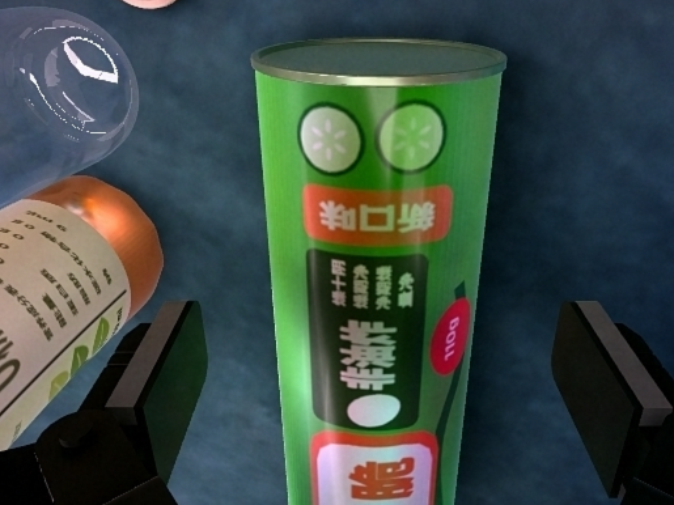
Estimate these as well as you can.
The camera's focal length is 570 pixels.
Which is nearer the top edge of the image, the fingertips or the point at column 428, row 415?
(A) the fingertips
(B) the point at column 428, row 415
A
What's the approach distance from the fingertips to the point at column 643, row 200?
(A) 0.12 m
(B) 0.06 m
B
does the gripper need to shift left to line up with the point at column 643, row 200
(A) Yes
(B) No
B
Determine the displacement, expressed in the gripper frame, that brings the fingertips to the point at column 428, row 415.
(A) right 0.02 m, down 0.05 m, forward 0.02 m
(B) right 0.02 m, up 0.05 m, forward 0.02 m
A
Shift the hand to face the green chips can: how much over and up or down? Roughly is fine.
Left 0.01 m, up 0.01 m
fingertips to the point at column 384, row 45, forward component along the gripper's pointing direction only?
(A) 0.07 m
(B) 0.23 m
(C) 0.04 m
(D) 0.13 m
A
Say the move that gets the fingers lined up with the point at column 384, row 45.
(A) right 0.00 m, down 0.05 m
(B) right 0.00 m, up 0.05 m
B
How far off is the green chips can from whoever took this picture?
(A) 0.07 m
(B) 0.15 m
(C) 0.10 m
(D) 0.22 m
B
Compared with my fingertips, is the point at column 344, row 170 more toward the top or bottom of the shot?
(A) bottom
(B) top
B
